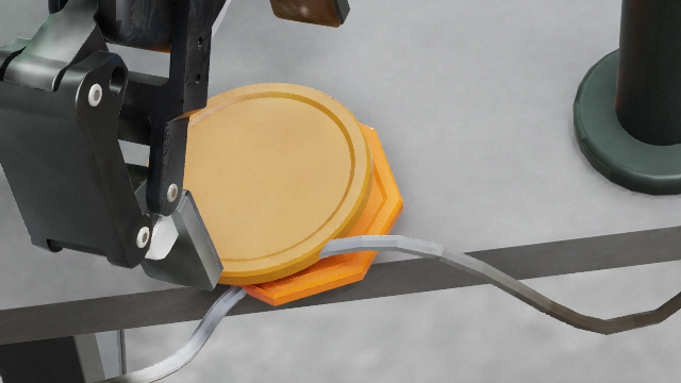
How far away from the viewer does pixel (586, 343) sit?
=> The depth is 150.5 cm.
Compute the depth of pixel (536, 285) in camera coordinates.
=> It's 153.3 cm away.
How far does pixel (420, 171) lie from the point of view of this shot?
=> Depth: 58.9 cm.
Would you say pixel (430, 140) is behind pixel (51, 230), depth-wise, from the camera's view? Answer yes or no.
=> yes
Give an estimate of the distance between pixel (62, 228) and pixel (586, 343).
=> Around 107.2 cm, point to point.
Of pixel (62, 228) and pixel (555, 56), which is a longer way from the camera?
=> It's pixel (555, 56).
